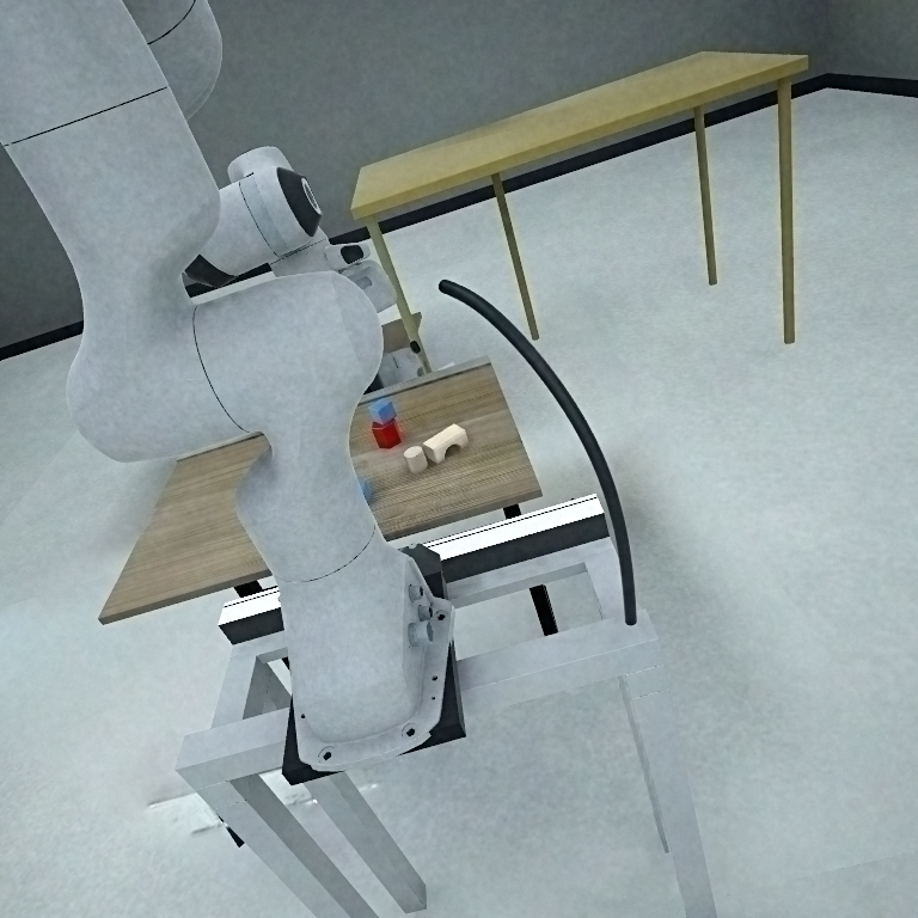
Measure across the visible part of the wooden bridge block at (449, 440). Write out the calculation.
Actual size ≈ 6.7 cm
Edges: (427, 455), (464, 431)
Size in pixels = √((464 - 427)² + (455 - 431)²) = 44 px
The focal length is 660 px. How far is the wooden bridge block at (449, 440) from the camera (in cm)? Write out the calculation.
Distance = focal length × actual size / size in pixels = 660 × 6.7 / 44 = 100.5 cm
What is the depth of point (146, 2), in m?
0.532
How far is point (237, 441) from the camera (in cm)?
124.9
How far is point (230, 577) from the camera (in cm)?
90.9
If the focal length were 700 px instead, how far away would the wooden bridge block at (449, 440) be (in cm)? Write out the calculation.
Distance = focal length × actual size / size in pixels = 700 × 6.7 / 44 = 106.6 cm
